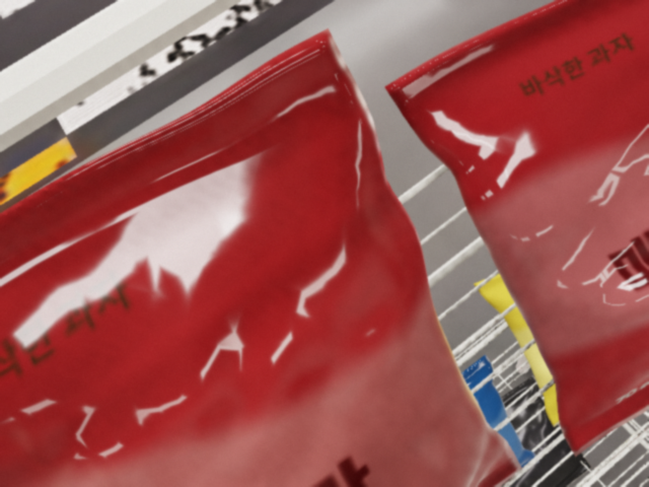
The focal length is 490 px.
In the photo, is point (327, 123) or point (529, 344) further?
point (529, 344)

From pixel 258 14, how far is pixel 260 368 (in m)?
1.538

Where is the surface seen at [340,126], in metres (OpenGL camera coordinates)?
(0.005, 0.034, -0.142)

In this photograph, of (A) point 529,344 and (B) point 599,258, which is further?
(A) point 529,344

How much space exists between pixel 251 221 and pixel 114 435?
2.79 inches

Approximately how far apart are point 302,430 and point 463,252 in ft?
0.566

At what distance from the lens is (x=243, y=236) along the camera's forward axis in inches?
5.56

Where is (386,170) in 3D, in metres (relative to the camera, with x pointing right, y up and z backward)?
(0.144, 0.167, -1.132)

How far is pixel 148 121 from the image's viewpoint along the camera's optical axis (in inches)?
53.55

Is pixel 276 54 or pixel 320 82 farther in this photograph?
pixel 276 54

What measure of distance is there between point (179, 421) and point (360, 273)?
6.8 cm

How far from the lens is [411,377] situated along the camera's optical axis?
6.47 inches

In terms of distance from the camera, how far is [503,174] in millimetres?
189

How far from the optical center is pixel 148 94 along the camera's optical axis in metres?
1.411

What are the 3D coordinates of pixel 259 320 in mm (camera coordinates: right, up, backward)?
(-19, -22, -144)

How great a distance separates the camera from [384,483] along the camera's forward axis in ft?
0.559

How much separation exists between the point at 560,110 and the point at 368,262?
10.4 cm

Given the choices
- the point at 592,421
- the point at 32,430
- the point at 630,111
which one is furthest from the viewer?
the point at 592,421

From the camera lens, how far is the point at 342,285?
149 mm

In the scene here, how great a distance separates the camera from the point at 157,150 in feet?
0.433

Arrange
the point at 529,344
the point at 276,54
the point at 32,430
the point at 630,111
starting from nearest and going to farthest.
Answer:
the point at 32,430, the point at 630,111, the point at 529,344, the point at 276,54

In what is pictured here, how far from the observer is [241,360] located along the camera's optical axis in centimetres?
14.4

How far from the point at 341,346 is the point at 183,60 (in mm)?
1484
